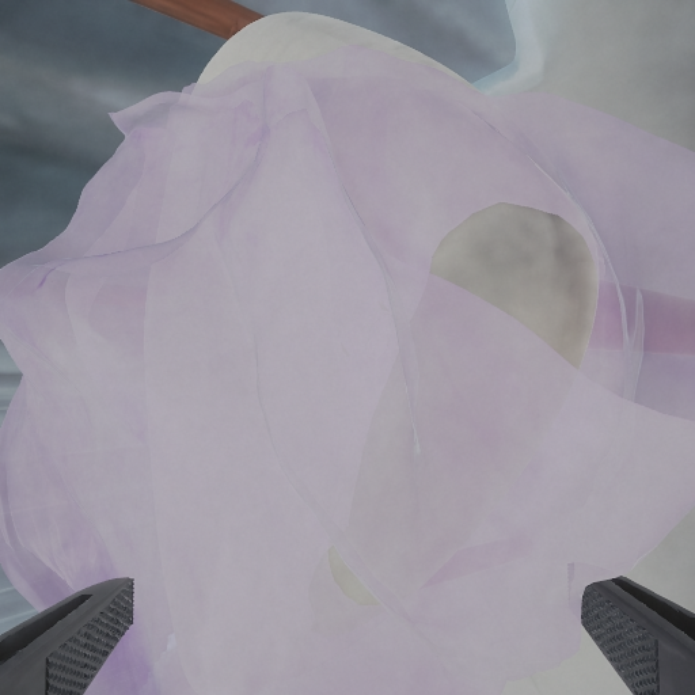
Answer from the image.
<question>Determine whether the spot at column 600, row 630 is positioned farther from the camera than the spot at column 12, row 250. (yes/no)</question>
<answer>No</answer>
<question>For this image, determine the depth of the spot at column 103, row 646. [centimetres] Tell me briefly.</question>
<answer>Estimated at 7.9 centimeters.</answer>
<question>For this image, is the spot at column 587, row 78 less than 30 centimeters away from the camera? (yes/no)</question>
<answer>No</answer>
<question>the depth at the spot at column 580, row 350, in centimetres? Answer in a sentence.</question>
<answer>It's 9.6 centimeters away.</answer>
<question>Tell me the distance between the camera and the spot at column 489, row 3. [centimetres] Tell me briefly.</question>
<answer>About 52.1 centimeters from the camera.</answer>
